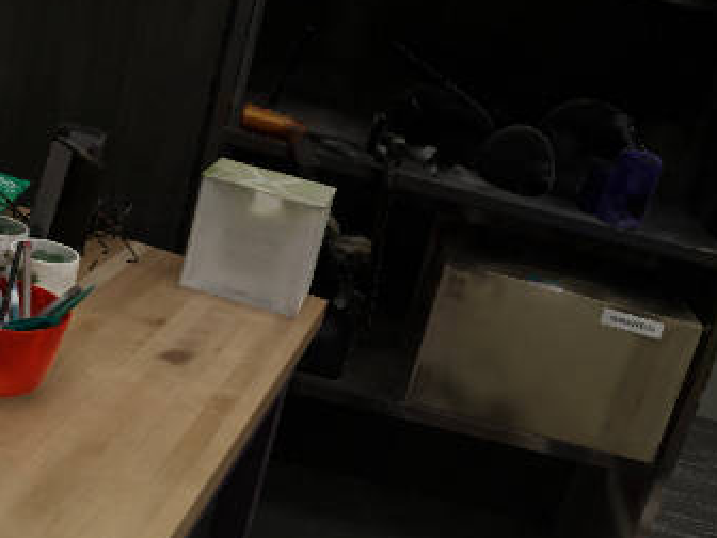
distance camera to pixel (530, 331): 2.09 m.
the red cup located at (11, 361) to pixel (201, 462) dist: 0.20 m.
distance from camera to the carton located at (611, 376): 2.11 m.
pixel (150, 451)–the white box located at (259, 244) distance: 0.48 m.
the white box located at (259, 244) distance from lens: 1.58 m.
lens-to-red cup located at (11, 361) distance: 1.15 m.
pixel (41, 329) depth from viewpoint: 1.20 m.
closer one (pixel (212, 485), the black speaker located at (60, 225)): Pixel (212, 485).
